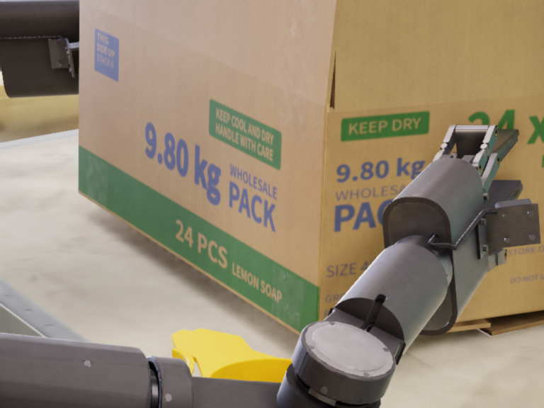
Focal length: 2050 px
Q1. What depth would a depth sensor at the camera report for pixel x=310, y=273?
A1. Approximately 1.42 meters

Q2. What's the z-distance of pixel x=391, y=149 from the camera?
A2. Approximately 1.41 meters

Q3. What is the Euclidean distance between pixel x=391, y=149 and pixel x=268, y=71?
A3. Approximately 0.11 meters

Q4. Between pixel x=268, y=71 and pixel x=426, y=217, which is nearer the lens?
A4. Pixel x=426, y=217

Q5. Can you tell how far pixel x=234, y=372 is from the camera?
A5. Approximately 1.30 meters

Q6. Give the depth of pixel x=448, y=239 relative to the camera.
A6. Approximately 1.25 meters

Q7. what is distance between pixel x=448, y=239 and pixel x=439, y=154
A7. Approximately 0.10 meters

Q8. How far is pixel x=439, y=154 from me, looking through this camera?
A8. Approximately 1.34 meters

